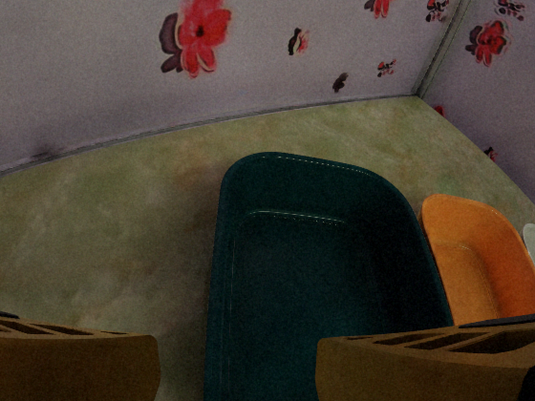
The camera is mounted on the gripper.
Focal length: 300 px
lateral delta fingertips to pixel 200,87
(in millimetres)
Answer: 71 millimetres left, more or less.
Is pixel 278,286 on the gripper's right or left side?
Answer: Pixel 278,286? right.
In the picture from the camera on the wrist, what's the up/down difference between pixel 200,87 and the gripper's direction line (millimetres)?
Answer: Should be 189 millimetres up.
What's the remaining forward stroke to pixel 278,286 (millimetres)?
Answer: 168 millimetres ahead.
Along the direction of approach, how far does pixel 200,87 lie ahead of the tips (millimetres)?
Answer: Roughly 292 millimetres ahead of the tips.
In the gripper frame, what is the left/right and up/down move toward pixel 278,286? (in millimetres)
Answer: It's 21 millimetres right and 27 millimetres down.
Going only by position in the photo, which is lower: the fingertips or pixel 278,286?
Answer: The fingertips are lower in the photo.
